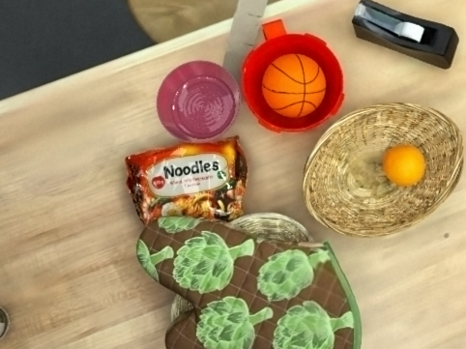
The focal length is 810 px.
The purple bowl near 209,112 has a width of 11.7 cm.
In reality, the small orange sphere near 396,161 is 5.8 cm wide.
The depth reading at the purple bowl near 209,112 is 117.0 cm.
